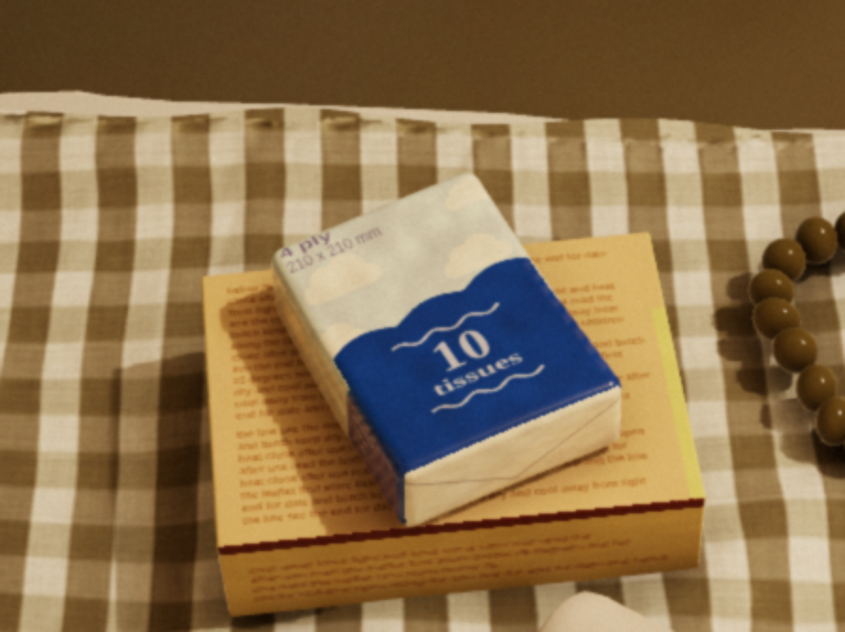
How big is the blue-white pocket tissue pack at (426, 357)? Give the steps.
Physical span ≈ 5.5 cm
Opposite edges: (331, 410), (551, 288)
Apparent span = √((551 − 331)² + (410 − 288)²) = 252 px
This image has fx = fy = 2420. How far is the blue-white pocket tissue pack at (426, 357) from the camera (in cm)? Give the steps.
Distance from the camera = focal length × physical span ÷ apparent span = 2420 × 5.5 ÷ 252 = 52.8 cm
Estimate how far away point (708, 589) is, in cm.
53.6
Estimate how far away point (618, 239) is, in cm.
56.2
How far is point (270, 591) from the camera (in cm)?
52.8
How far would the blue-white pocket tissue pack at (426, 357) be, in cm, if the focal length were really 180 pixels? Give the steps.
Distance from the camera = focal length × physical span ÷ apparent span = 180 × 5.5 ÷ 252 = 3.9 cm
